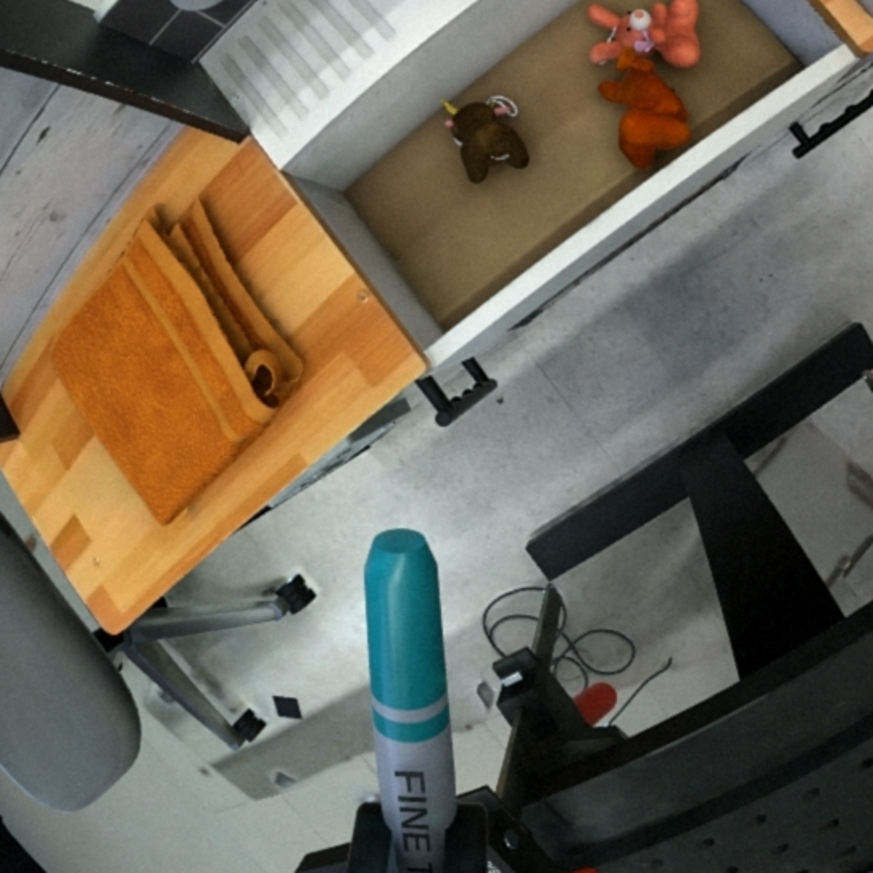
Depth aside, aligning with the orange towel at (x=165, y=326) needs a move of 196 millimetres left and 36 millimetres up.
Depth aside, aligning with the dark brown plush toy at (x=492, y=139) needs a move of 20 millimetres right and 149 millimetres up.
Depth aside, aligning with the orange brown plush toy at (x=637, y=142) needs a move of 111 millimetres right and 148 millimetres up.
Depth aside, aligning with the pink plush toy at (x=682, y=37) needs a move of 144 millimetres right and 225 millimetres up.
